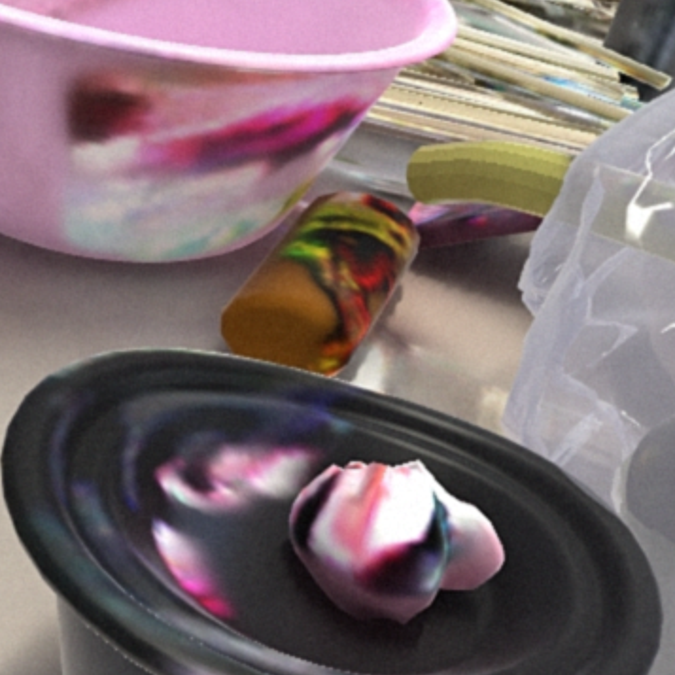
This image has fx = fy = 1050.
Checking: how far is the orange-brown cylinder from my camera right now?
Roughly 32.4 cm.

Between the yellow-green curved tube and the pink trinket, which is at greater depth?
The yellow-green curved tube.

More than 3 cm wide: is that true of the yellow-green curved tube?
No.

